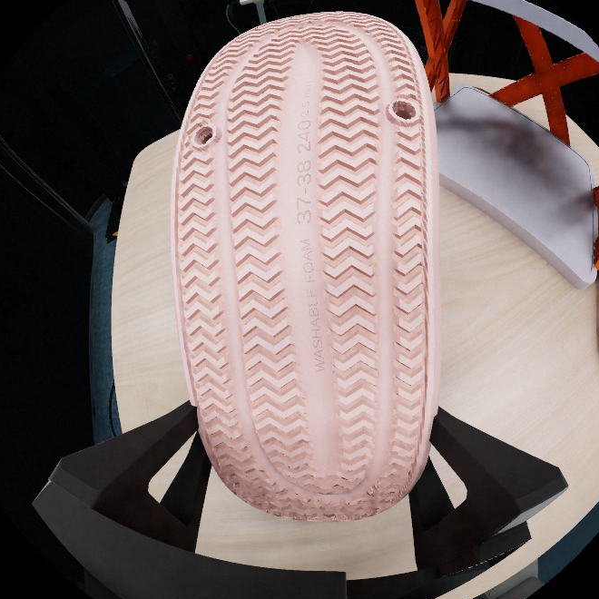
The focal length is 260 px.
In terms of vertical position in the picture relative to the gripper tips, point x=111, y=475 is further down.
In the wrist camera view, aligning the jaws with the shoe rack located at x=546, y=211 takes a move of 0.22 metres right and 0.09 metres up.
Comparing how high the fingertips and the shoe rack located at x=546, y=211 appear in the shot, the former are lower.
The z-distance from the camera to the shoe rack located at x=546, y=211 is 0.16 metres.
